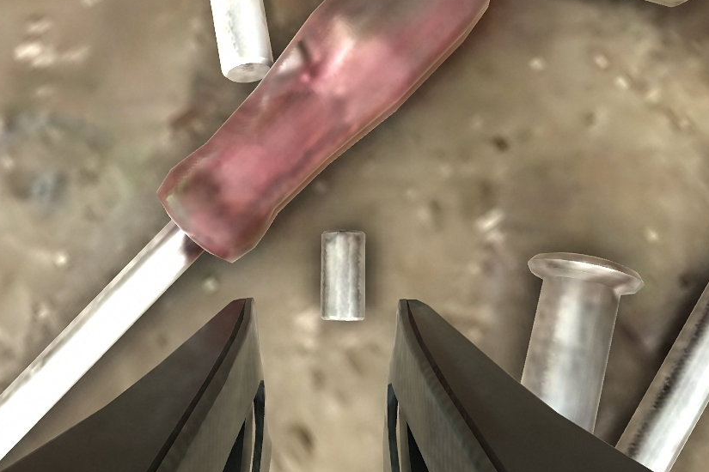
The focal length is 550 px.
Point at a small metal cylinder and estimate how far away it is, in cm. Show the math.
Pixel: (337, 299)
Opposite edges: (342, 230), (342, 320)
Apparent size = 320 − 230 = 90 px
Physical size ≈ 1.9 cm
Depth = focal length × physical size ÷ apparent size = 550 × 1.9 ÷ 90 = 11.6 cm
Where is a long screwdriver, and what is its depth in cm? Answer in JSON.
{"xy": [408, 13], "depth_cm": 10.6}
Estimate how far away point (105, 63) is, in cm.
13.7
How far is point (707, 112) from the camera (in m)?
0.128
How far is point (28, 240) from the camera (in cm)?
13.2
